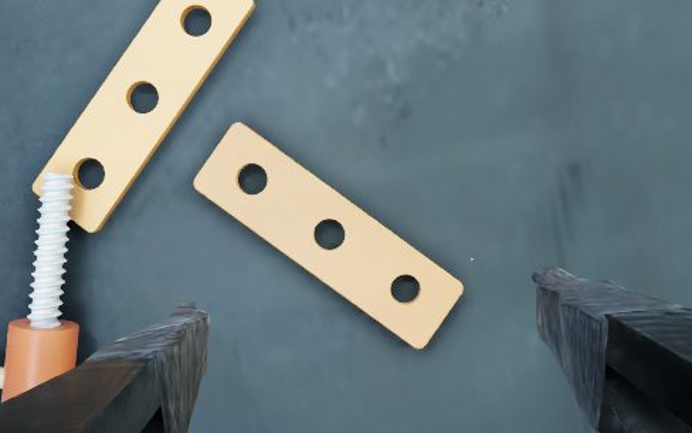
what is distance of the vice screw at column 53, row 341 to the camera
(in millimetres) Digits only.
270
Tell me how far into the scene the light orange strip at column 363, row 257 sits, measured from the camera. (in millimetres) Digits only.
285
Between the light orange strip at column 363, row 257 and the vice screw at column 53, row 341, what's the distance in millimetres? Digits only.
118
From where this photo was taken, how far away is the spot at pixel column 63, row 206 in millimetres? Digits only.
275
